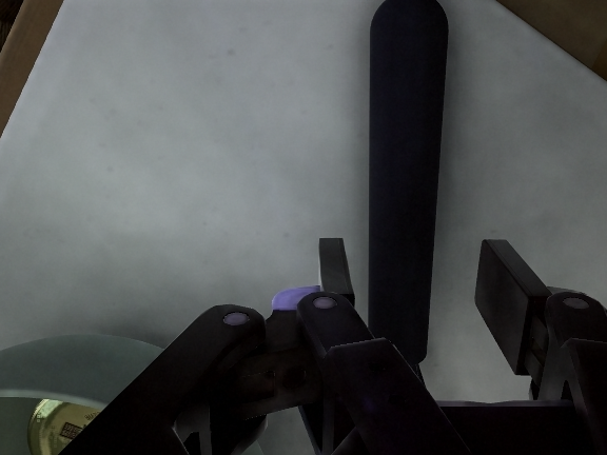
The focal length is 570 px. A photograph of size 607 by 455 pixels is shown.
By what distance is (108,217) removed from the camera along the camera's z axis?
0.212 meters

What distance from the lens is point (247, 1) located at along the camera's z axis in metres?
0.184

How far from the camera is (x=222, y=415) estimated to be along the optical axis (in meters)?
0.119

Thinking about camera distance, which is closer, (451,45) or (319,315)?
(319,315)

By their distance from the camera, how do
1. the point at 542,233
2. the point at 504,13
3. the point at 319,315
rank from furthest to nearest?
1. the point at 542,233
2. the point at 504,13
3. the point at 319,315

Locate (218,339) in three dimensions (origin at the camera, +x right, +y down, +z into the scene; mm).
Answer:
(-16, 21, 109)

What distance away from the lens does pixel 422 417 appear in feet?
0.268

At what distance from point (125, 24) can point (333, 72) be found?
0.228ft

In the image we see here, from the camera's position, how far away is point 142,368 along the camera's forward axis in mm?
174

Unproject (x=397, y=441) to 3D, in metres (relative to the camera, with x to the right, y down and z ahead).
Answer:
(0.013, 0.029, 0.077)

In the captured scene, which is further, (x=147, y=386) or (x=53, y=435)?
(x=53, y=435)

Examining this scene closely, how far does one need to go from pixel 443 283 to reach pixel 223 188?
91 millimetres

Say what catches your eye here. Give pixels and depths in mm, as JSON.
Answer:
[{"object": "black whisk", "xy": [408, 112], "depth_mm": 171}]

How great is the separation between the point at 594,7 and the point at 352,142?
0.114 metres

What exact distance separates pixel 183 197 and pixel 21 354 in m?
0.074

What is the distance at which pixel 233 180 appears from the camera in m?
0.206

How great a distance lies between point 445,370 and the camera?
0.235 meters

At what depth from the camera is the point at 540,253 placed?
0.706 feet
